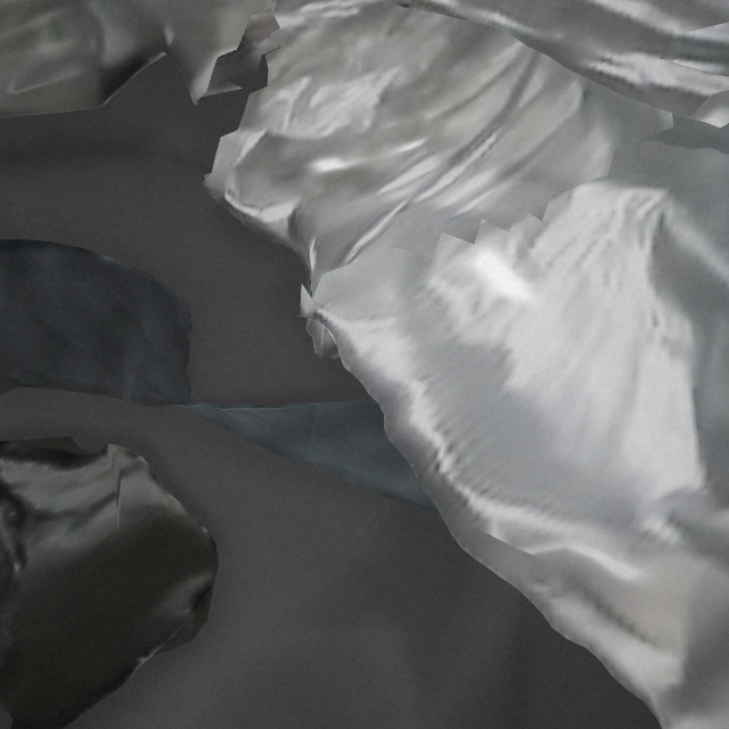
From the lens, point (406, 379) is about 143mm away.
From the lens, point (257, 457) is about 317mm away.
From the lens, point (95, 396) is about 318mm away.
From the lens, point (83, 535) is about 252mm away.
From the lens, point (213, 343) is about 333mm away.
From the lens, point (353, 617) is about 299mm away.
